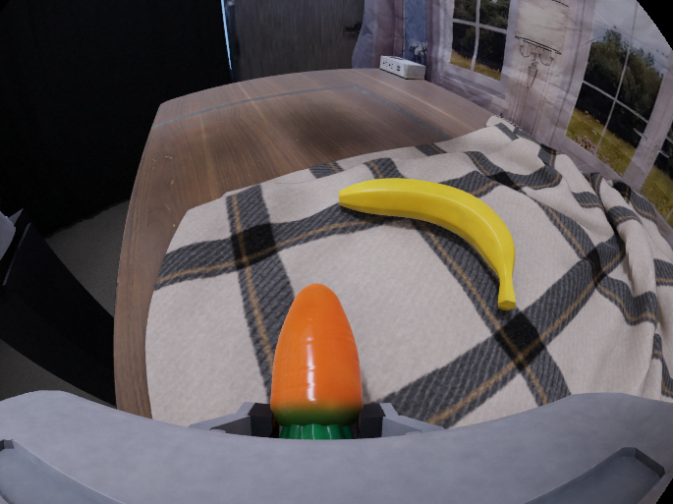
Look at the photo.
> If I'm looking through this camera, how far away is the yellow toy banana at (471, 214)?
In this image, the depth of the yellow toy banana at (471, 214) is roughly 21.4 cm.
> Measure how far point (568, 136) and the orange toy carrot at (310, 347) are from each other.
distance from point (568, 136) to the orange toy carrot at (310, 347) is roughly 63.6 cm
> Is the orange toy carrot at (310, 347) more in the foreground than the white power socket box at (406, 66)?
yes
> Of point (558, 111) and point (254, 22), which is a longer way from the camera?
Between point (254, 22) and point (558, 111), the one that lies farther from the camera is point (254, 22).
